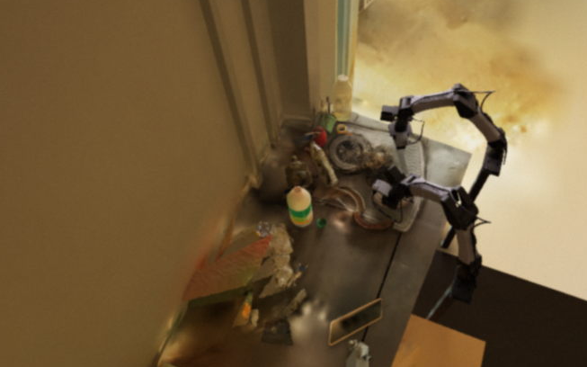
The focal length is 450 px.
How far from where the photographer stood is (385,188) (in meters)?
1.870

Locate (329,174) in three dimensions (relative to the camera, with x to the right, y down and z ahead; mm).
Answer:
(161, -42, 2023)

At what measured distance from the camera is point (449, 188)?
1.553 meters

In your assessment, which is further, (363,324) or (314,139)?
(314,139)

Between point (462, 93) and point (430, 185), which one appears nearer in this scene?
point (430, 185)

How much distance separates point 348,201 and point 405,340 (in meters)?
0.707

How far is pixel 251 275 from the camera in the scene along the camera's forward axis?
67.20 inches

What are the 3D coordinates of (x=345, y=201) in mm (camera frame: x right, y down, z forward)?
(233, 78, 2021)

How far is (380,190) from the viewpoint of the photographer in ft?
6.118

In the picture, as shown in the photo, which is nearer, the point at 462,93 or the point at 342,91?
the point at 462,93

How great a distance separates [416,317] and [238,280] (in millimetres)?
936

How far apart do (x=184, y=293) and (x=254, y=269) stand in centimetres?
29.2

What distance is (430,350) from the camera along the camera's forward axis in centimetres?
206.5

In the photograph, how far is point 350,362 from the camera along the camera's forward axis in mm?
1655

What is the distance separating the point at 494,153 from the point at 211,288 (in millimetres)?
1358

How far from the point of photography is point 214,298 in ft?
5.890

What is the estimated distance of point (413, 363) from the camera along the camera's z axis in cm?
204.2
